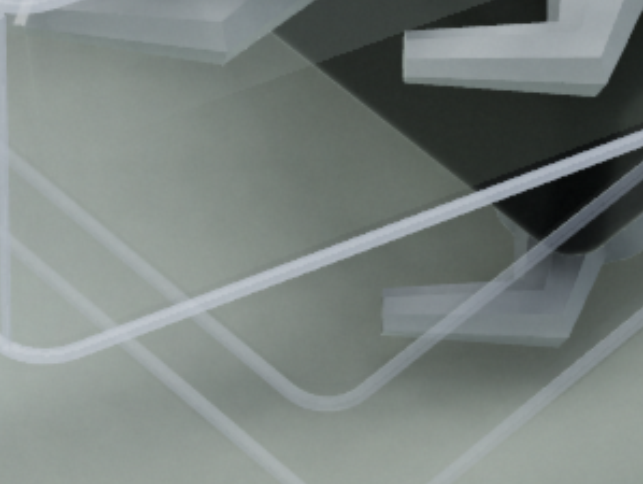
Query: depth of the point at column 534, row 209
Roughly is fine.
Result: ~48 centimetres.
Query: What's the depth of the point at column 418, row 312 in this frame? Roughly is fine.
Result: ~49 centimetres.
Query: depth of the point at column 562, row 207
Roughly is fine.
Result: ~48 centimetres.
Query: camera to the point at column 398, row 328 distance pls
Roughly is fine.
Result: ~49 centimetres.
Query: Range to the point at column 405, row 297? Roughly is fine.
Result: ~49 centimetres.
Query: The point at column 463, row 287 and the point at column 398, row 328: distance? Roughly is fine.
Result: ~1 centimetre.
